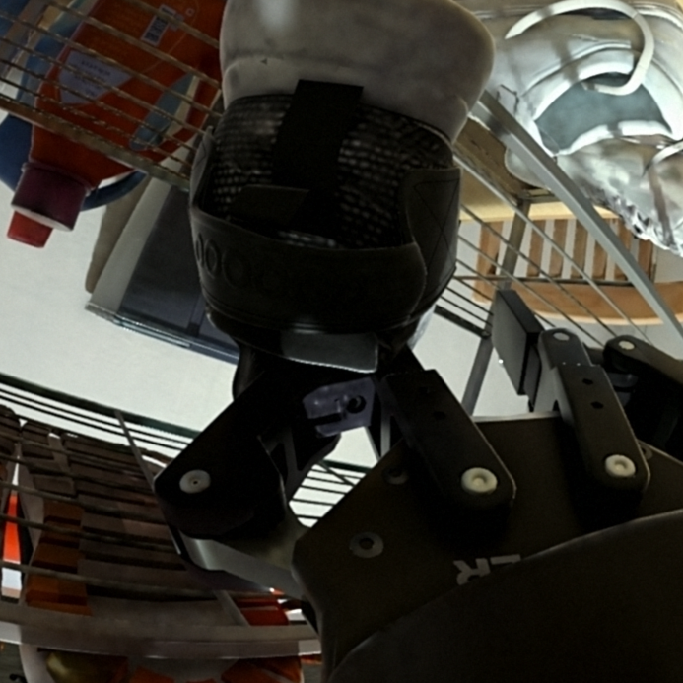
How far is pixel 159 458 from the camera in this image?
0.302 metres

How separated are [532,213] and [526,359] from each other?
0.628m

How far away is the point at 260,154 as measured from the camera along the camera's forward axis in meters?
0.095

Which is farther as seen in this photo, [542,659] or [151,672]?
[151,672]

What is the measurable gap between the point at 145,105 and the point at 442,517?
0.846 feet

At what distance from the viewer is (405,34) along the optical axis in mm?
83

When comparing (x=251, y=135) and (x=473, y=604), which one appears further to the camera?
(x=251, y=135)

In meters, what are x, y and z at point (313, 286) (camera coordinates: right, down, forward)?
(-0.005, -0.010, 0.085)

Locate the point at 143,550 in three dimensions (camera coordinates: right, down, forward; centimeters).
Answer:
(-7.9, 8.3, 16.6)

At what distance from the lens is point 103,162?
1.263 ft

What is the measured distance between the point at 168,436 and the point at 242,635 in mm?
689

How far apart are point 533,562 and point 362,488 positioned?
1.74 inches

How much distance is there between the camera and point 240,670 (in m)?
0.121

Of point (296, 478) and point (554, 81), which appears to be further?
point (554, 81)

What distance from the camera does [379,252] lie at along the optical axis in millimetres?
85

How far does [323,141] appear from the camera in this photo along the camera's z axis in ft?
0.301

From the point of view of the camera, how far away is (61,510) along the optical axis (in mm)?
170
